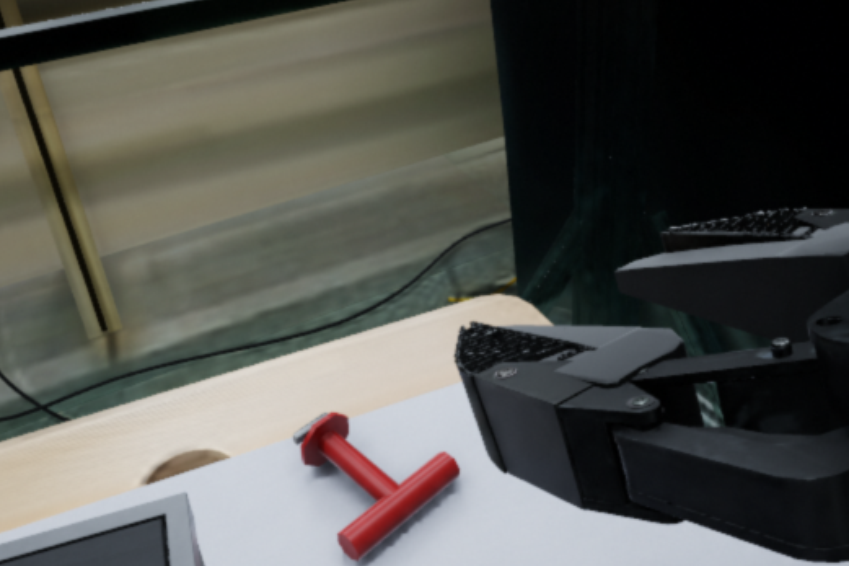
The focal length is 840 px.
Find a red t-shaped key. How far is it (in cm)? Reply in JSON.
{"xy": [357, 534], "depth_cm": 37.8}
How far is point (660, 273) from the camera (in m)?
0.262
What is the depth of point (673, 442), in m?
0.158
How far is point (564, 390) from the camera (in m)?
0.182
